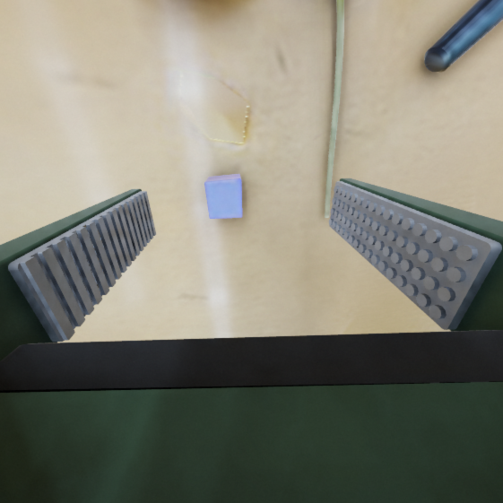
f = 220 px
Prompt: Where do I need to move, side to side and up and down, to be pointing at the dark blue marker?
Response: right: 14.0 cm / up: 9.4 cm

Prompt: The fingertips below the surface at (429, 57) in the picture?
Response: yes

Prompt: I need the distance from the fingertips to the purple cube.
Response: 5.0 cm

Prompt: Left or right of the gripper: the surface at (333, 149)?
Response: right

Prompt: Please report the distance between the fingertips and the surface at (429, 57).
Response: 16.8 cm

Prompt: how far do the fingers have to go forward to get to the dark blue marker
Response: 6.5 cm

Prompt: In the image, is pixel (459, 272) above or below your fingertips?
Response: below

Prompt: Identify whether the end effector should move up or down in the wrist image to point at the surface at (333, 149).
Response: up

